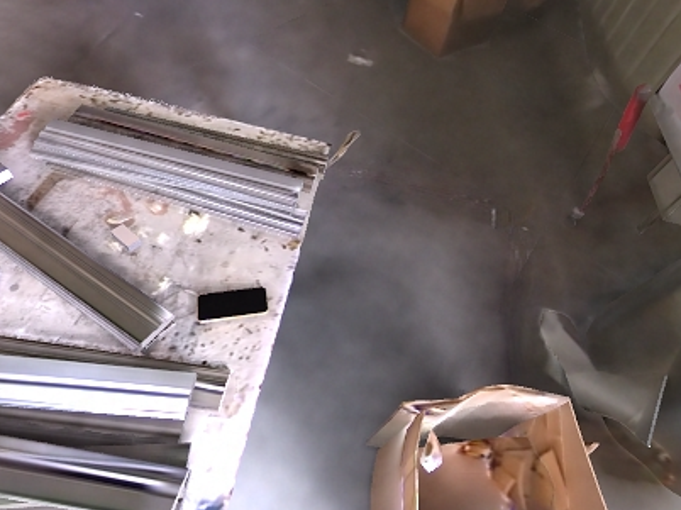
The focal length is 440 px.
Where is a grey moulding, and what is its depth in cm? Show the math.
Position in the image: (178, 166)
Endpoints: (40, 131), (299, 195)
Size in the image = √((299 - 40)² + (195 - 131)²) = 267 px
True size ≈ 60.5 cm
Distance = focal length · true size / size in the image = 440 · 60.5 / 267 = 99.7 cm
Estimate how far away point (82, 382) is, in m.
0.736
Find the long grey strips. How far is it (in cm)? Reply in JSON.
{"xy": [49, 471], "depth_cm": 64.2}
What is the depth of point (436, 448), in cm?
106.6
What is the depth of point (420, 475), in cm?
124.6
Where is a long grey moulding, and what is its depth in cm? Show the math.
Position in the image: (22, 390)
Endpoints: (15, 406), (19, 355)
Size in the image = √((19 - 15)² + (406 - 355)²) = 51 px
True size ≈ 8.1 cm
Distance = focal length · true size / size in the image = 440 · 8.1 / 51 = 69.9 cm
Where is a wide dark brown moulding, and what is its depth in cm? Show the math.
Position in the image: (109, 295)
Endpoints: (33, 267), (58, 233)
Size in the image = √((58 - 33)² + (267 - 233)²) = 42 px
True size ≈ 8.0 cm
Distance = focal length · true size / size in the image = 440 · 8.0 / 42 = 83.8 cm
